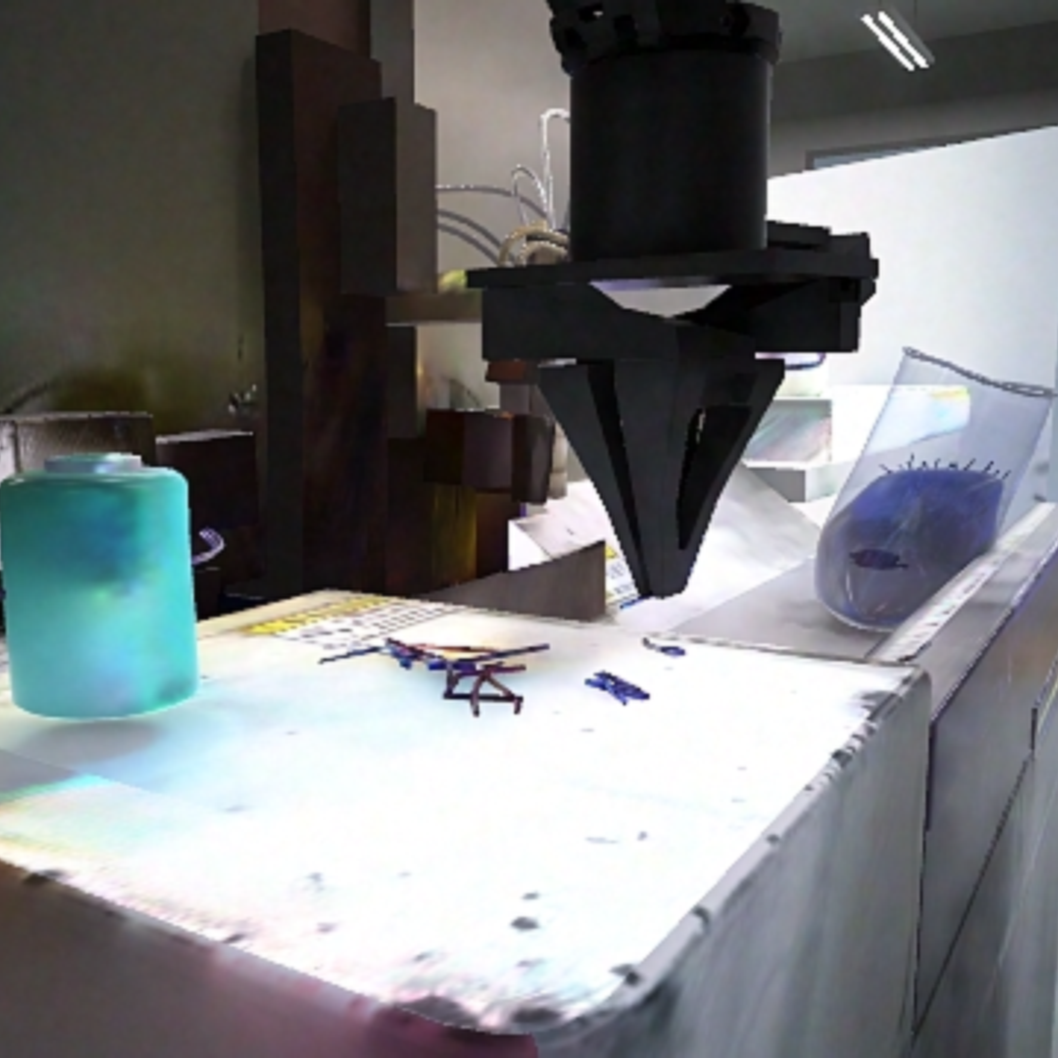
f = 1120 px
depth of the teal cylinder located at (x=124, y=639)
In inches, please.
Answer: 12.0 inches
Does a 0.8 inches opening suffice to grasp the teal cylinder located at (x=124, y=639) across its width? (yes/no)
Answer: no
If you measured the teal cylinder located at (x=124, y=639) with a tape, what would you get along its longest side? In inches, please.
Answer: 2.8 inches
